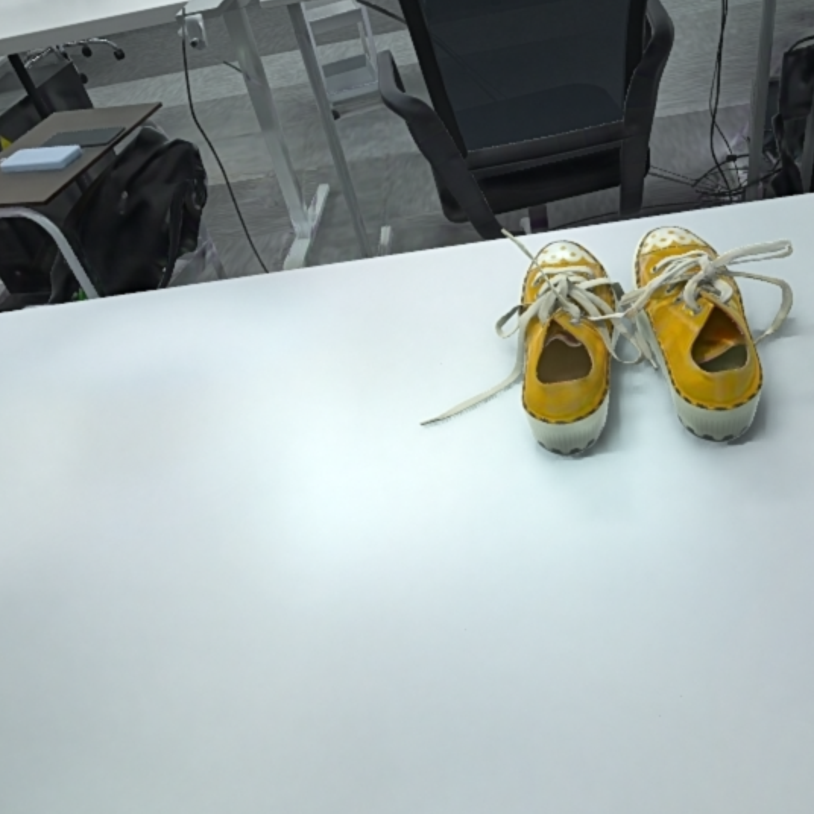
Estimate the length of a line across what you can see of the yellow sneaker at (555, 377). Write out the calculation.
Physical size ≈ 6.4 cm
Endpoints: (524, 377), (610, 379)
Size in the image = √((610 - 524)² + (379 - 377)²) = 86 px
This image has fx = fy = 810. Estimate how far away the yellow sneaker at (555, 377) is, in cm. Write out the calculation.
Depth = focal length × physical size / size in the image = 810 × 6.4 / 86 = 60.3 cm
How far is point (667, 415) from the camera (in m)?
0.62
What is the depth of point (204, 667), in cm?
53.2
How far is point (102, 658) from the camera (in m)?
0.55
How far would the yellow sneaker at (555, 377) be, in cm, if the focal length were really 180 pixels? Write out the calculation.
Depth = focal length × physical size / size in the image = 180 × 6.4 / 86 = 13.4 cm
